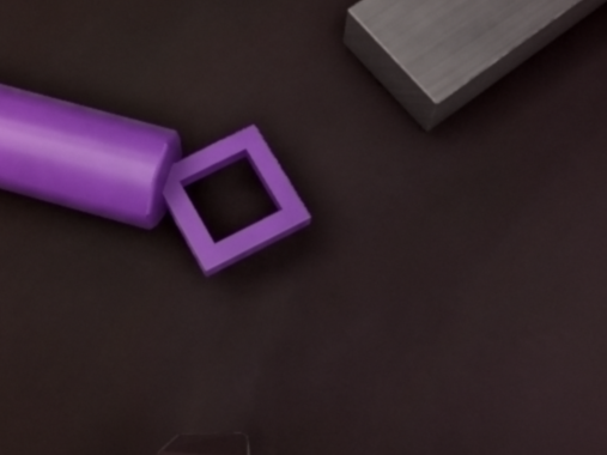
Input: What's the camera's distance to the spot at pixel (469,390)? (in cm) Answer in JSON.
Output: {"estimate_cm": 16.9}
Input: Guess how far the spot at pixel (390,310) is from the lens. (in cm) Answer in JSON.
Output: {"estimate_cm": 17.3}
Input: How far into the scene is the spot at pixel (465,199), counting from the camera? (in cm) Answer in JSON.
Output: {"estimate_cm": 18.1}
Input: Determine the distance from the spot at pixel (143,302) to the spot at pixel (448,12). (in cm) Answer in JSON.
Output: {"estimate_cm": 7.4}
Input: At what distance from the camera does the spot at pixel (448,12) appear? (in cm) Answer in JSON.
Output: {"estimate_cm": 18.0}
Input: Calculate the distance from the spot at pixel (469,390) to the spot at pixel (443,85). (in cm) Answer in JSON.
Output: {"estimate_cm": 5.2}
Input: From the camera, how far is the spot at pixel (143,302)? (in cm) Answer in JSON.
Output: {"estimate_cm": 17.1}
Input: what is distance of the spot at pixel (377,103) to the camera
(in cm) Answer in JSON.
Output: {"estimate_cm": 18.7}
